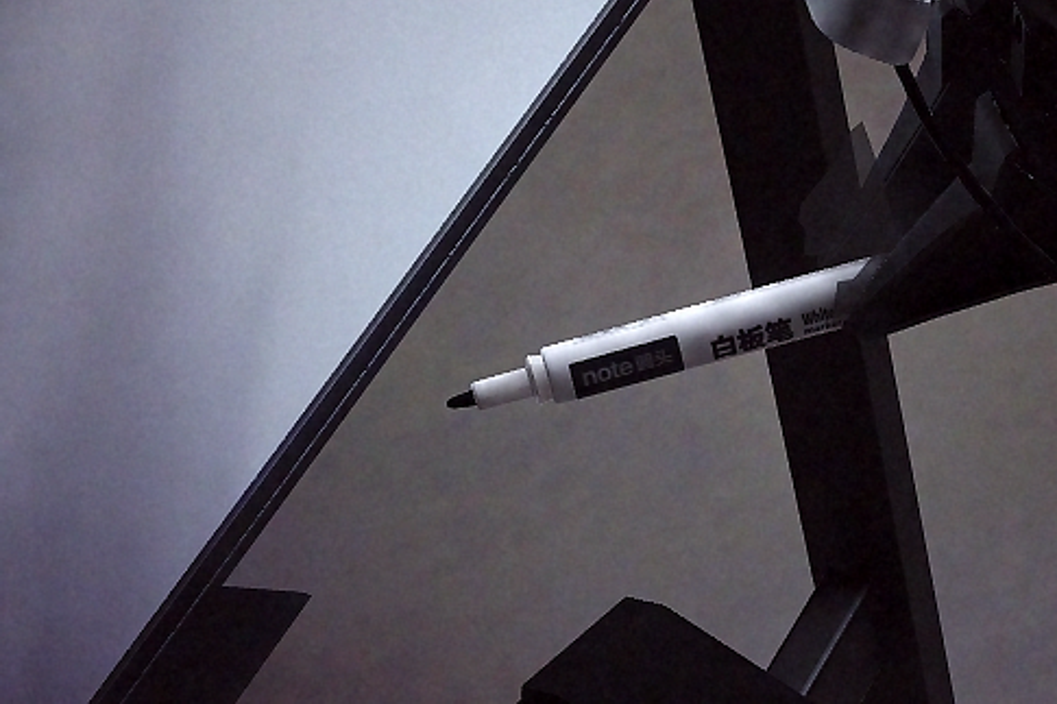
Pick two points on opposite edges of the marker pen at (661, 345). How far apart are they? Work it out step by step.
Real span ≈ 1.5 cm
Opposite edges: (653, 317), (669, 374)
Apparent span = sqrt((669 - 653)^2 + (374 - 317)^2) = 59 px
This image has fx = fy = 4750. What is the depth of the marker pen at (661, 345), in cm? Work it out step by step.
Distance = focal length * real span / apparent span = 4750 * 1.5 / 59 = 120.8 cm
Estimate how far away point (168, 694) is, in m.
1.314
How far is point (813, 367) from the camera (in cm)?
169.5
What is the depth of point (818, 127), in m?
1.606
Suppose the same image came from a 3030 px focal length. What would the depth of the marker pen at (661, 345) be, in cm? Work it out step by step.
Distance = focal length * real span / apparent span = 3030 * 1.5 / 59 = 77.0 cm
